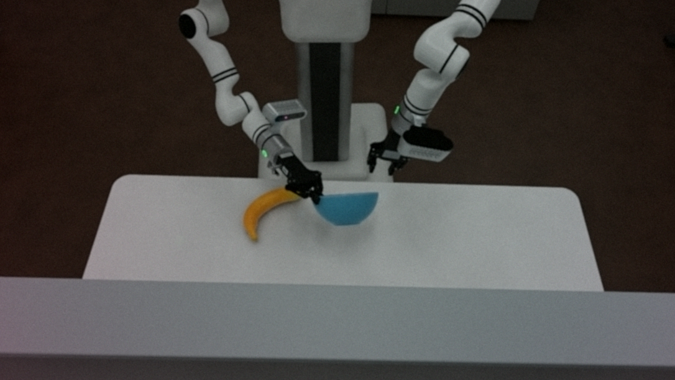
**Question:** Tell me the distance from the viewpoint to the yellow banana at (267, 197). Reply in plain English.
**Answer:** The z-distance from the camera to the yellow banana at (267, 197) is 1.37m.

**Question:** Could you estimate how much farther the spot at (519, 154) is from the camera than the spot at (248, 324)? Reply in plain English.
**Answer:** The difference in camera distance, the spot at (519, 154) minus the spot at (248, 324), is 1.95m.

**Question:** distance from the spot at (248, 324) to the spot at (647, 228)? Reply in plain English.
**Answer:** The segment joining the spot at (248, 324) and the spot at (647, 228) has a length of 2.21m.

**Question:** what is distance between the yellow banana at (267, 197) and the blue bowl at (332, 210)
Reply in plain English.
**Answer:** Measured point to point, the yellow banana at (267, 197) and the blue bowl at (332, 210) are 0.27m apart.

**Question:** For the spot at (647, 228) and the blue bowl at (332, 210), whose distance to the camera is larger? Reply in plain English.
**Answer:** Comparing the blue bowl at (332, 210) and the spot at (647, 228), the more distant object is the spot at (647, 228).

